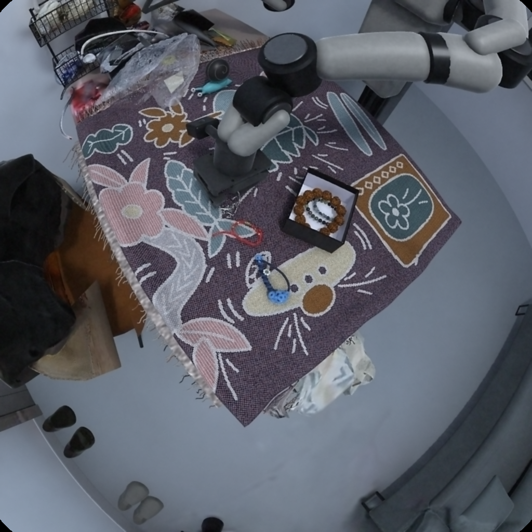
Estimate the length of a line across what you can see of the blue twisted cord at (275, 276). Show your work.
True size ≈ 4.0 cm
Opposite edges: (263, 281), (284, 273)
Apparent size = √((284 - 263)² + (281 - 273)²) = 22 px
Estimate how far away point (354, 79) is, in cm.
21.0
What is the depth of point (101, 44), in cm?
46.0
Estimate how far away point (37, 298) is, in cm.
32.2
